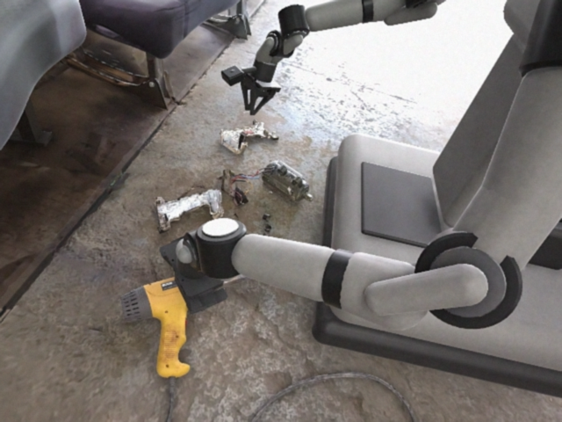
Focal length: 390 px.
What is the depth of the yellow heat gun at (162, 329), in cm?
65.7
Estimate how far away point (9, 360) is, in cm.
61.1
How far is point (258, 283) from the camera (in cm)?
79.0
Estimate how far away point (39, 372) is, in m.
0.61
